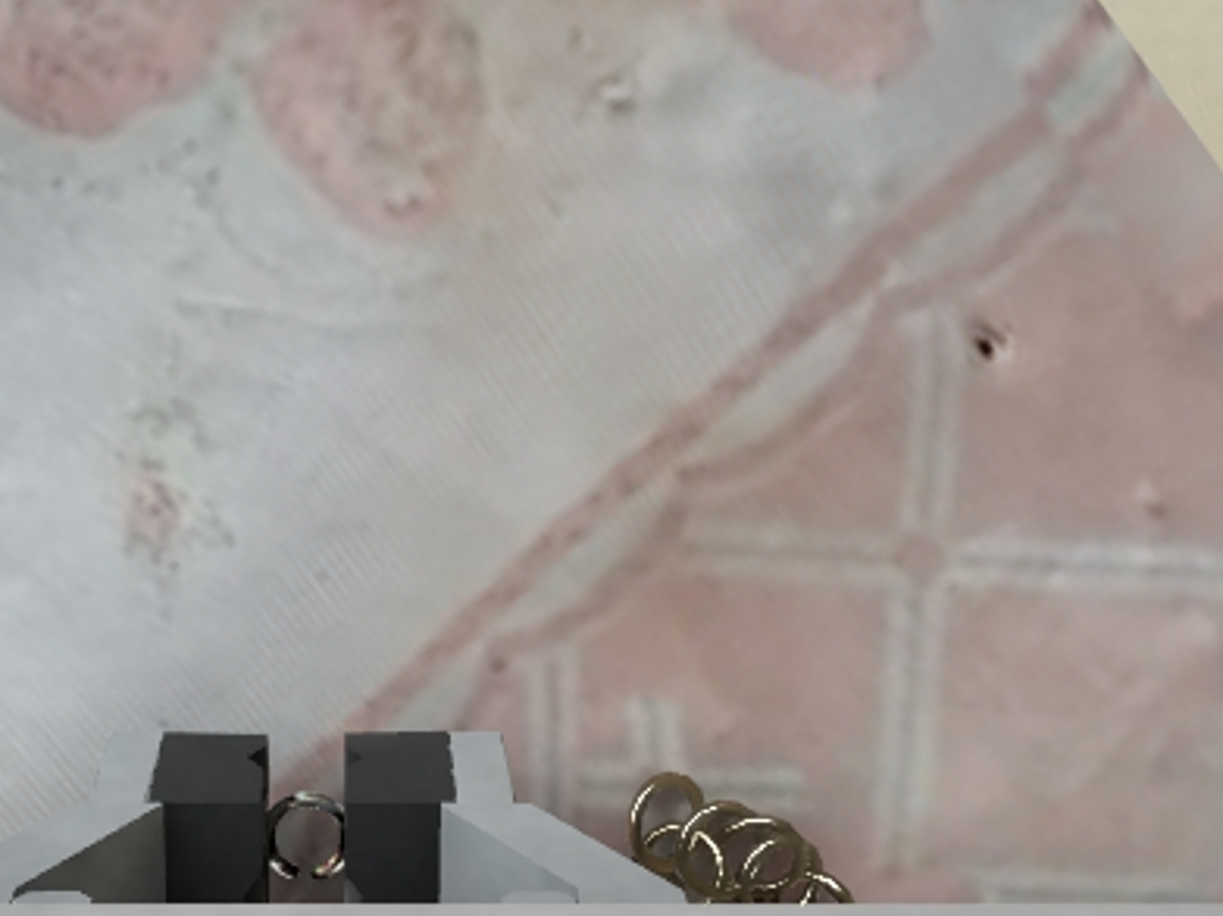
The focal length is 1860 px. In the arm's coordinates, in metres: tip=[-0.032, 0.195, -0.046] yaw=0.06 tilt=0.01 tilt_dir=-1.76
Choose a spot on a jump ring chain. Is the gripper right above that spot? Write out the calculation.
Jump ring chain: at (745, 876)
Where the gripper would land: (310, 745)
Error right in the image ~ 0.043 m
Error up in the image ~ -0.012 m
Image right, in the arm's axes = (cos(yaw), sin(yaw)) = (cos(0.06), sin(0.06)) = (0.998, 0.060)
Image up, in the arm's axes = (-sin(yaw), cos(yaw)) = (-0.060, 0.998)
Move = error right * image right + error up * image up = 0.043 * (0.998, 0.060) + (-0.012) * (-0.060, 0.998) = (0.044, -0.009) m
Goal = tip + move = (-0.032, 0.195) + (0.044, -0.009) = (0.012, 0.186) m
Distance to move = sqrt(0.044**2 + (-0.009)**2) = 0.045 m
Lined up (within 0.02 m)? 0.045 >= 0.02, so no
